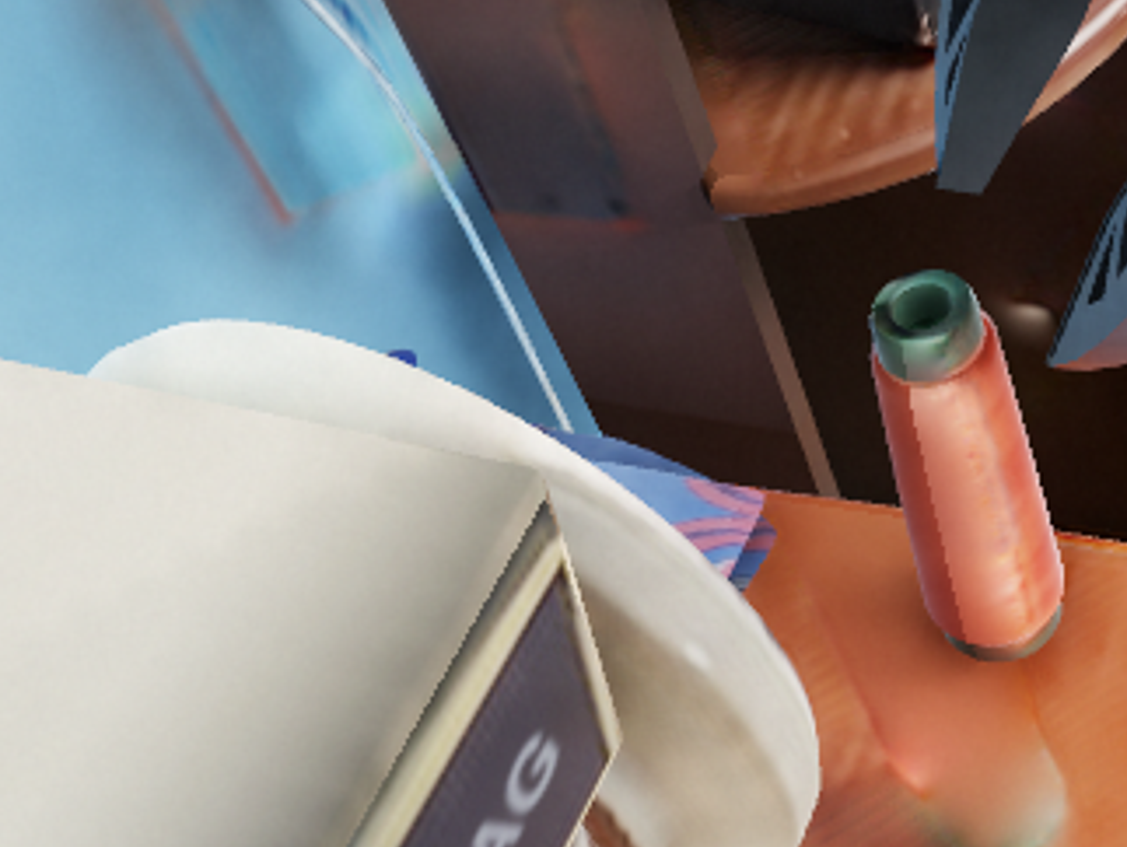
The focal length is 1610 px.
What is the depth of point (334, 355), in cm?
15.8
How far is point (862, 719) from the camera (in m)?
0.410
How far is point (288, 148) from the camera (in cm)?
76.9
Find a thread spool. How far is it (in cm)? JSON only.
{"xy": [922, 386], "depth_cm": 33.5}
